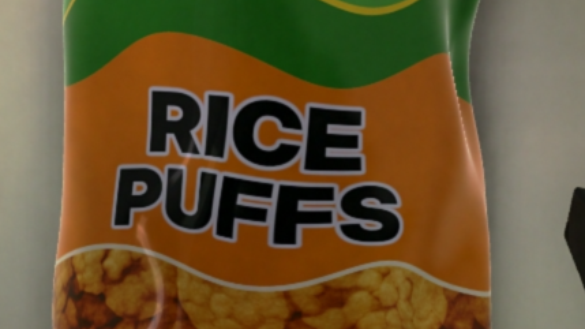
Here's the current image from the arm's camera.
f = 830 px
whats closer to the camera the surface at <426, 198> or the surface at <542, 15>
=> surface at <426, 198>
camera to the surface at <323, 63> distance pls
Give it in cm. Digits only.
=> 13.5
Does the surface at <68, 89> sit beyond the 10 cm mark from the camera? Yes or no?
=> yes
how far away is the surface at <426, 198> from the surface at <117, 311>
Give it in cm. Digits only.
=> 5.7
Please report the distance between the lens and the surface at <209, 86>. Give it in cm. Digits only.
=> 13.7
Any idea how far the surface at <209, 86> is from the surface at <300, 321> in cm? Digits only.
=> 4.2
Could you estimate how far the surface at <300, 321> is from the camera in cm? Digits only.
=> 13.8
The surface at <117, 311>: less than 10 cm from camera? Yes or no?
=> no
